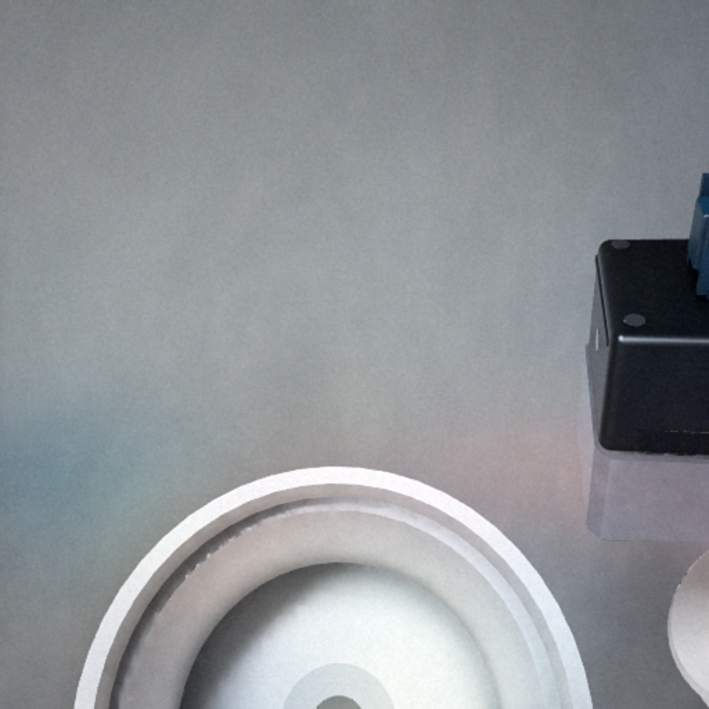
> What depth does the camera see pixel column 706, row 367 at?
I'd say 4.5 inches.
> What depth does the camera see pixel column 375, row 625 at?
I'd say 4.1 inches.
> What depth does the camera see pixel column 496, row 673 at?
I'd say 3.8 inches.
